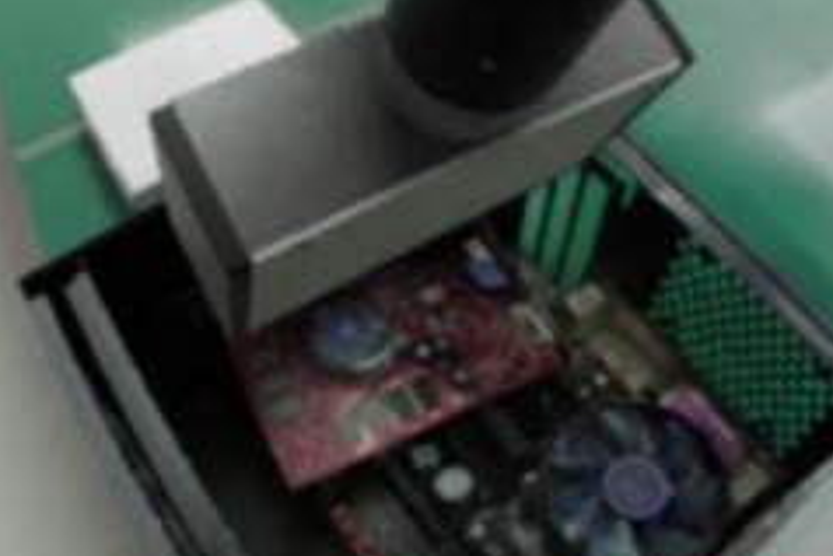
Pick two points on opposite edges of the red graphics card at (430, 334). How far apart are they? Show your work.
Real size ≈ 16.8 cm
Edge pixels: (255, 412), (531, 290)
Size in pixels = sqrt((531 - 255)^2 + (412 - 290)^2) = 302 px
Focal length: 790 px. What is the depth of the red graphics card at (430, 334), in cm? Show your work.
Distance = focal length * real size / size in pixels = 790 * 16.8 / 302 = 43.9 cm
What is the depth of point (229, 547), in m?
0.244
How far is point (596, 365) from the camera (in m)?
0.463
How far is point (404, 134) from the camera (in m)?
0.181
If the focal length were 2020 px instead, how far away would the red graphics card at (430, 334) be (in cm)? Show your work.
Distance = focal length * real size / size in pixels = 2020 * 16.8 / 302 = 112.4 cm
